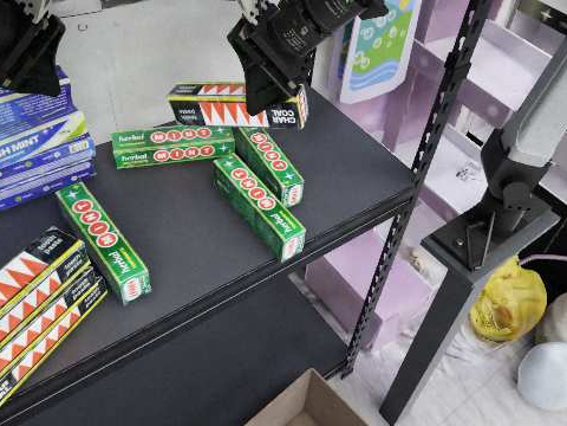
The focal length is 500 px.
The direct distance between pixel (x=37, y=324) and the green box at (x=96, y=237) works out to 136 mm.
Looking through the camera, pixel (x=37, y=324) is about 540 mm away.
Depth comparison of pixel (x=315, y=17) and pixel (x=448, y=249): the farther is pixel (x=448, y=249).
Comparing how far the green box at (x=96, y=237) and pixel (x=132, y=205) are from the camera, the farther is pixel (x=132, y=205).
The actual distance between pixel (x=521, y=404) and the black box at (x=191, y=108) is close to 1177 mm.
